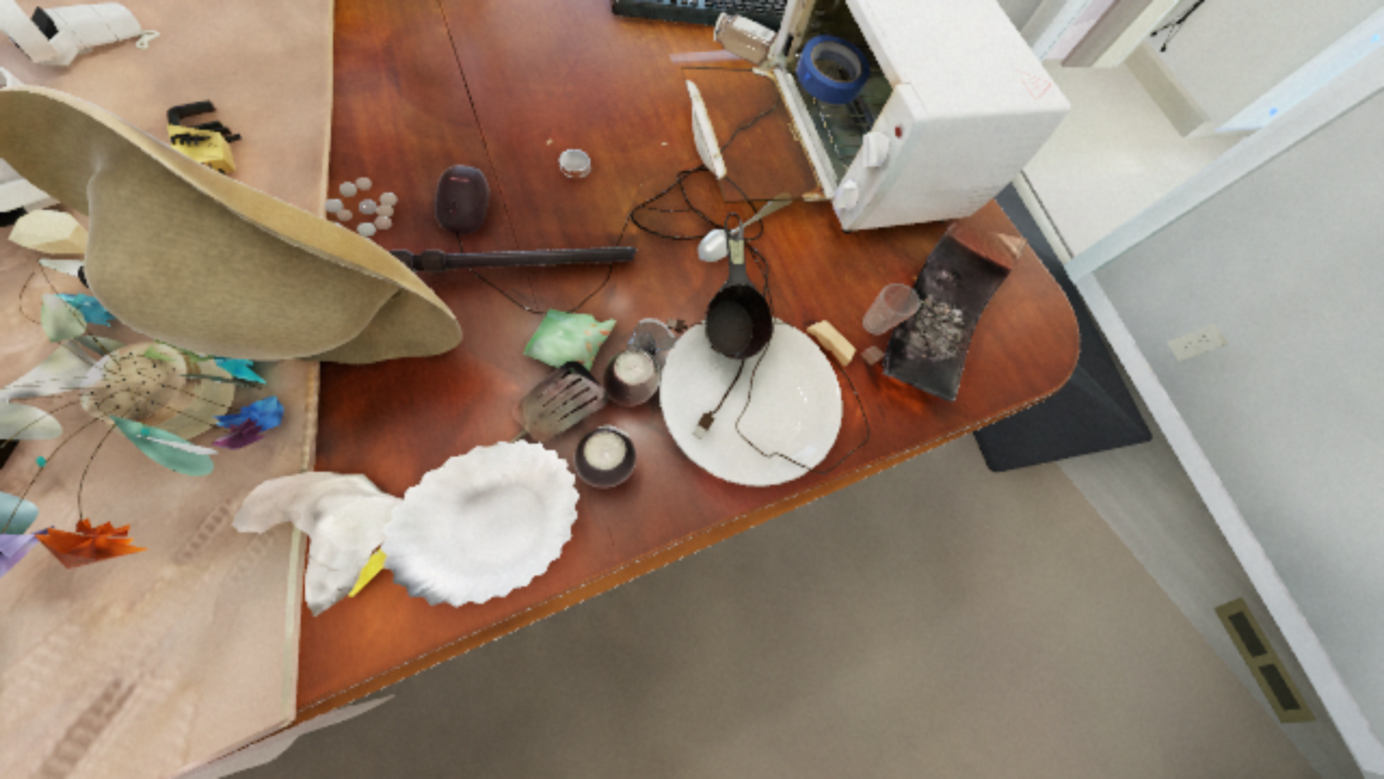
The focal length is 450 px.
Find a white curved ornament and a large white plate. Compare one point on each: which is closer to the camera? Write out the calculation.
White curved ornament: pixel (340, 529), depth ≈ 39.6 cm
Large white plate: pixel (803, 425), depth ≈ 56.0 cm
Comparison: 39.6 < 56.0
Closer: white curved ornament
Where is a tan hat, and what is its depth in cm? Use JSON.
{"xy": [288, 282], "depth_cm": 38.7}
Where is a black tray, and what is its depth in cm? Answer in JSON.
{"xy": [928, 332], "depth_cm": 63.9}
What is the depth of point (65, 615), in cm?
39.9
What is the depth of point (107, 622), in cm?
40.1
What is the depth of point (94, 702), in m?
0.381
